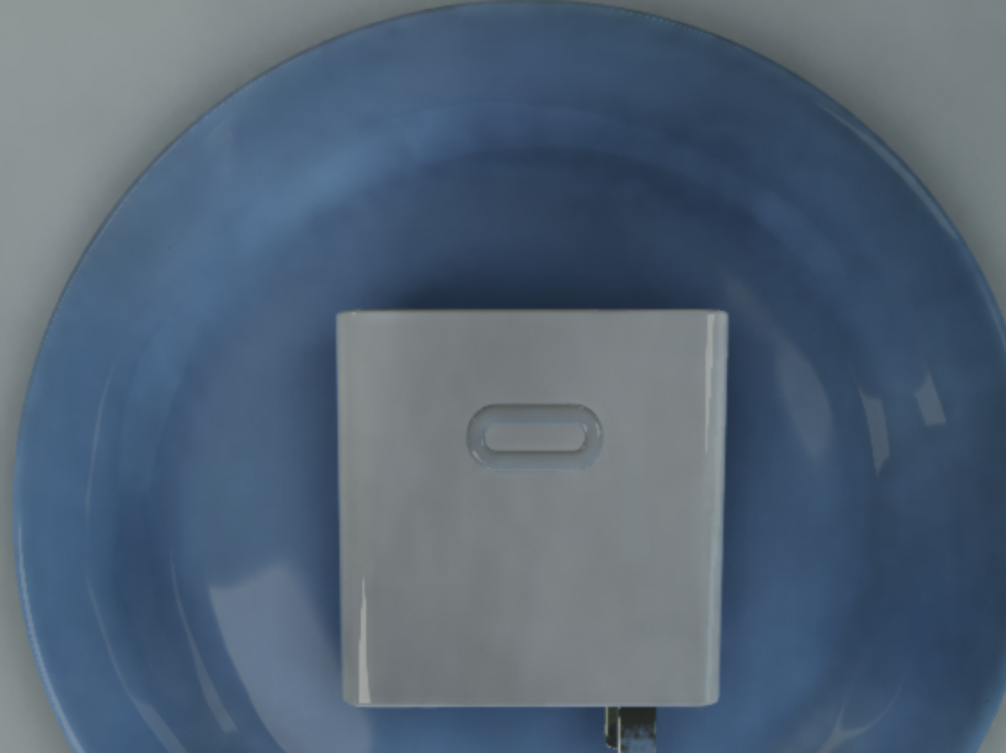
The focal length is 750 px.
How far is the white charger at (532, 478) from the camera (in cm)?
11.1
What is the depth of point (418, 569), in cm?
11.3
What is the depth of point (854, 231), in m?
0.128
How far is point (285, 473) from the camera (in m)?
0.140
